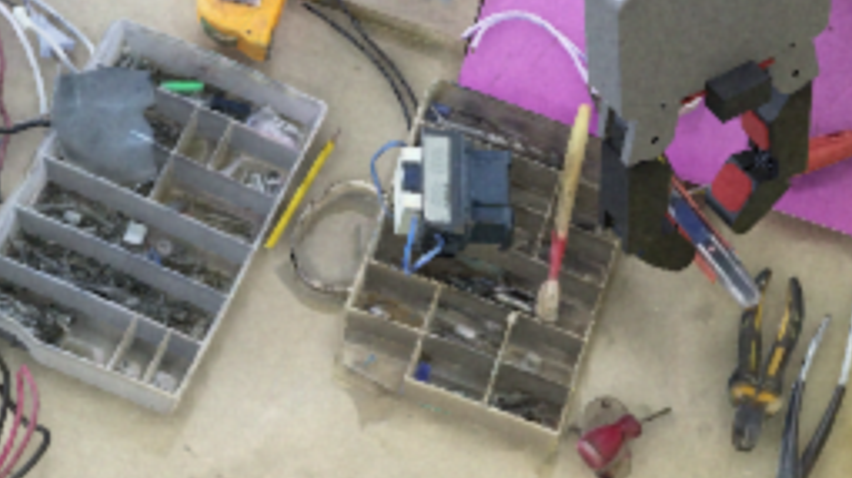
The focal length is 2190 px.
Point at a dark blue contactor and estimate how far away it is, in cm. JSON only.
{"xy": [439, 185], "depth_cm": 164.3}
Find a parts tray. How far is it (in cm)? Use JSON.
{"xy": [85, 235], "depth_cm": 163.0}
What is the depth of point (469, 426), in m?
1.68
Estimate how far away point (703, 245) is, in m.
1.66
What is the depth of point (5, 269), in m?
1.63
